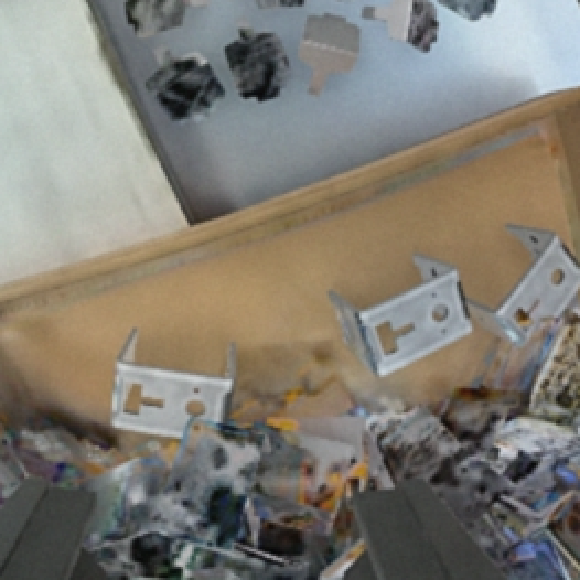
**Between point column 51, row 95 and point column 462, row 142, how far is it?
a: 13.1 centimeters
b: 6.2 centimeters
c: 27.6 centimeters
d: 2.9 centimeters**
a

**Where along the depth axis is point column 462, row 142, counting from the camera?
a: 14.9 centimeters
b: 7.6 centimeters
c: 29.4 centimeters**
a

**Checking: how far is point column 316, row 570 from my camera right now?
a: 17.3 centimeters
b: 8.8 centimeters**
a

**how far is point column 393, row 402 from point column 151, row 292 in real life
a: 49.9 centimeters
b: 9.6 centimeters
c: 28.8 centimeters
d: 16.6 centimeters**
b

